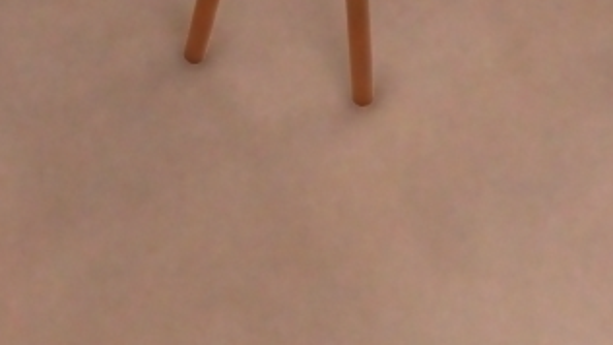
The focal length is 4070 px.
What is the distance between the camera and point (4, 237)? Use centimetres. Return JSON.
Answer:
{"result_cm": 362}
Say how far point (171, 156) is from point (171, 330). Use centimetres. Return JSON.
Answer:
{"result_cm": 16}
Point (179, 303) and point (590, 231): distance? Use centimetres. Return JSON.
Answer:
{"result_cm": 37}
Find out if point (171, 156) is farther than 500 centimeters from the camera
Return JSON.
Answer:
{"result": false}
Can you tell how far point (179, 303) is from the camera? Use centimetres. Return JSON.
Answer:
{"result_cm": 360}
